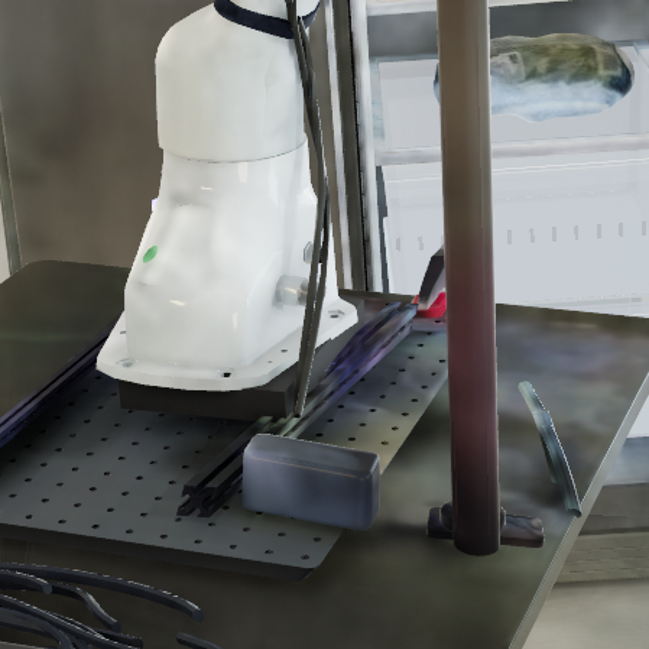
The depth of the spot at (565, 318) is 1.78 m.
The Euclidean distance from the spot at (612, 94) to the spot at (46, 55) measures 0.75 m.
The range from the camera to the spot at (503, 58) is 2.76 m.
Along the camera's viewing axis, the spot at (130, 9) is 2.44 m out.
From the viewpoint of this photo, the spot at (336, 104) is 2.48 m away.
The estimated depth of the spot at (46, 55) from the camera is 2.47 m.
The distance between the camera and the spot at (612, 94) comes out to 2.74 m.
